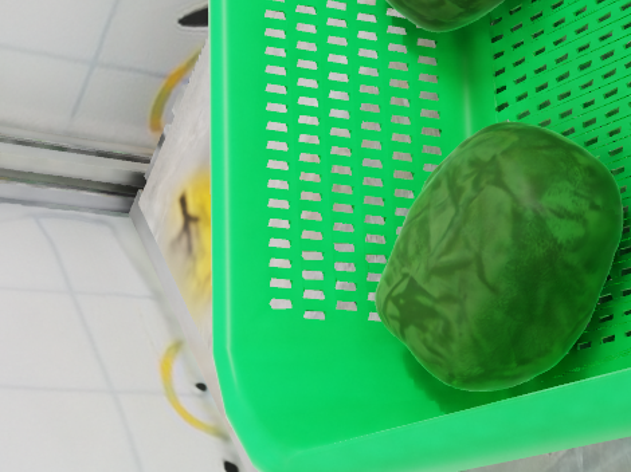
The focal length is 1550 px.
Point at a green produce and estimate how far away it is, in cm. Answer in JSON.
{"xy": [517, 207], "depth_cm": 48.3}
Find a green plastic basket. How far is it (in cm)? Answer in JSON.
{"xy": [330, 370], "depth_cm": 53.5}
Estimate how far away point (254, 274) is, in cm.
53.8
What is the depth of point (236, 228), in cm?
54.0
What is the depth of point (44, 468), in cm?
70.4
